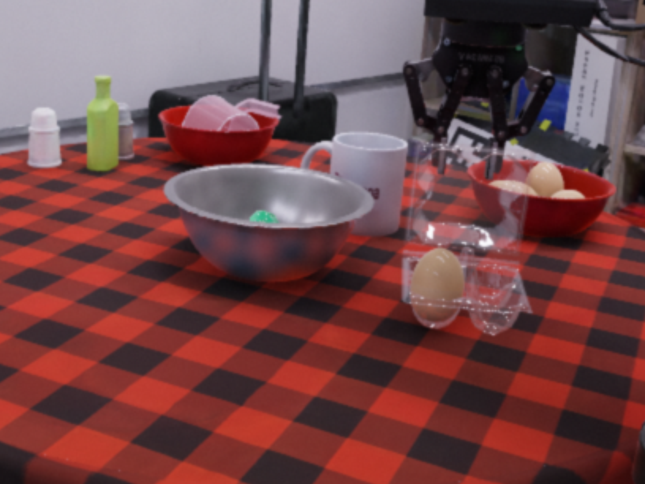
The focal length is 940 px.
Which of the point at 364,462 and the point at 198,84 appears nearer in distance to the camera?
the point at 364,462

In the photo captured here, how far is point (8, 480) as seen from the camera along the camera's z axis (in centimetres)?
57.3

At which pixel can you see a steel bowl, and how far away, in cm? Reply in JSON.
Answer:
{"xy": [304, 249], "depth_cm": 83.7}

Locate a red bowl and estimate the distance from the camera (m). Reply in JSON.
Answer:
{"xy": [226, 149], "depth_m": 1.210}

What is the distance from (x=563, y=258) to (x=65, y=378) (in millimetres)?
557

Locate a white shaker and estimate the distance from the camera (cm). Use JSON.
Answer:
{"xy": [40, 147], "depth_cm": 117.0}

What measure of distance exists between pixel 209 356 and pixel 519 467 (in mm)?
245

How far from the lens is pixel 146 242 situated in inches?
37.51

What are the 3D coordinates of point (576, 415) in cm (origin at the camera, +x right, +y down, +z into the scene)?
(18.1, 12.4, 69.3)

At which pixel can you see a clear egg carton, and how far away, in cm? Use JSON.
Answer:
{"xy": [446, 198], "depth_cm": 89.6}

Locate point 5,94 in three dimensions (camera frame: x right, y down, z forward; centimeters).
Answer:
(-69.0, -32.1, 199.4)

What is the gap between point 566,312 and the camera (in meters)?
0.87

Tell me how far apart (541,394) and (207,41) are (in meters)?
1.87

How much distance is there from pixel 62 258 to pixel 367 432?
0.39 metres

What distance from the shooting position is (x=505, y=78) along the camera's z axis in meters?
0.85

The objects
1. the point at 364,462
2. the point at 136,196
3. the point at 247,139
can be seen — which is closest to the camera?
the point at 364,462

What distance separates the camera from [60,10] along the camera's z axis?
2.04 metres

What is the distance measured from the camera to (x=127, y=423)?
2.055 ft

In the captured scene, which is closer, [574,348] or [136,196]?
[574,348]

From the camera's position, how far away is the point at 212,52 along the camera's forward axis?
2.44m

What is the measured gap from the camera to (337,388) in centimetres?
69.8
